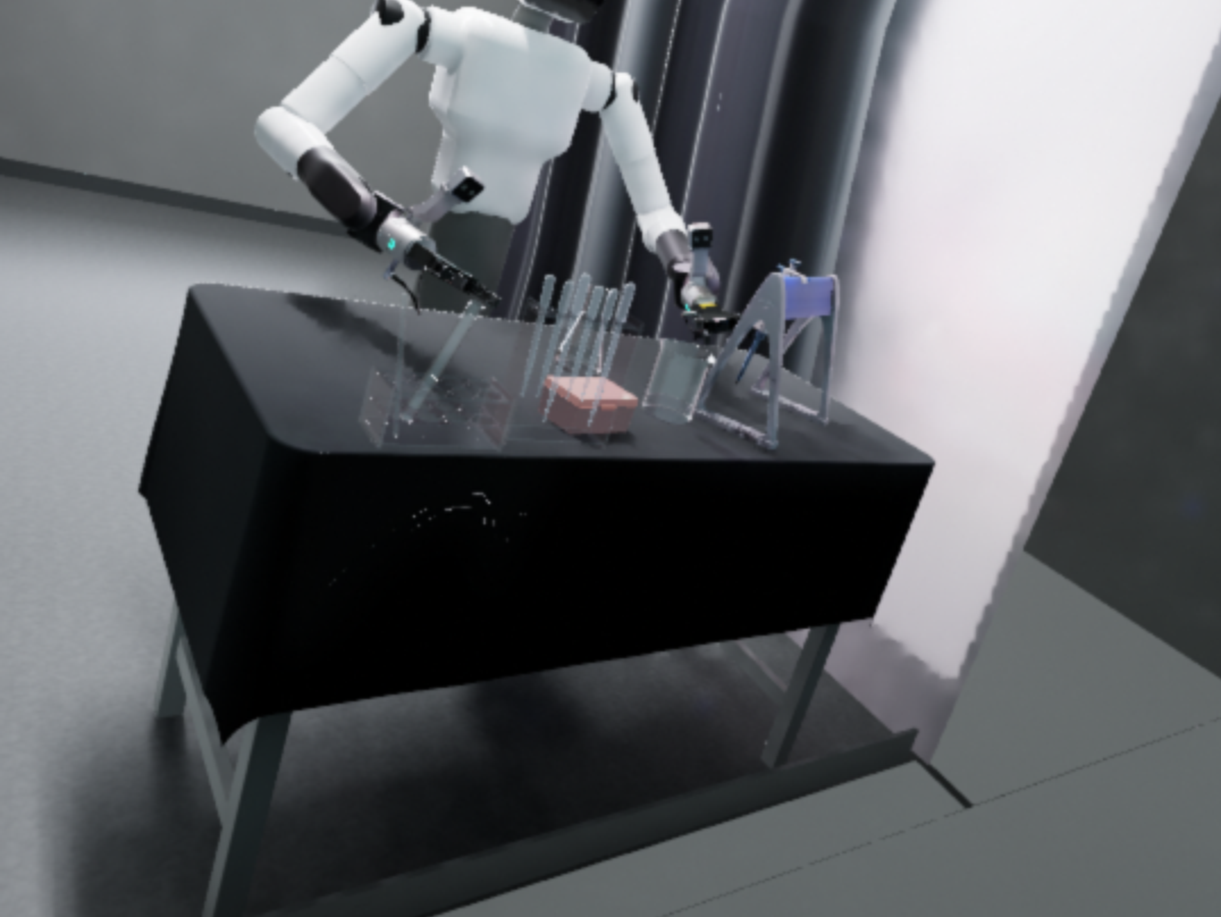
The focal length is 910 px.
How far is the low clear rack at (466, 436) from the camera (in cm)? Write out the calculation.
Physical size ≈ 17.2 cm
Edge pixels: (362, 406), (510, 417)
Apparent size = √((510 - 362)² + (417 - 406)²) = 148 px
Distance from the camera = focal length · physical size / apparent size = 910 · 17.2 / 148 = 105.8 cm
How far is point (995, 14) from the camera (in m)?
2.151
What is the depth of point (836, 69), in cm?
237.9
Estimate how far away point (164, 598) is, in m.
1.816
